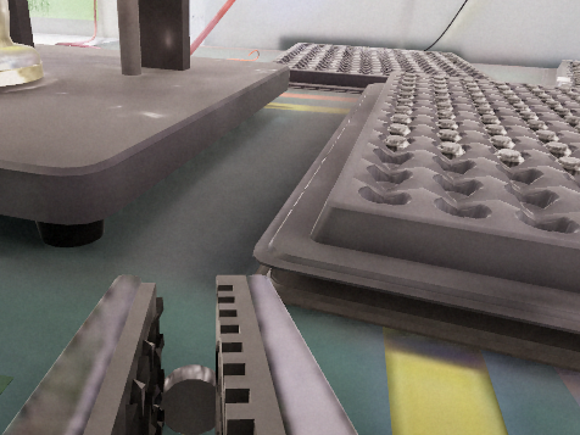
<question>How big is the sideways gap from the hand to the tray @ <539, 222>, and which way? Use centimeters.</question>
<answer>right: 8.4</answer>
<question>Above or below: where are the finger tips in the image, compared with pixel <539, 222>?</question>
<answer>below</answer>
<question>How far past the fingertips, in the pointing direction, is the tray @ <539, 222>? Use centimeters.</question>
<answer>4.5</answer>
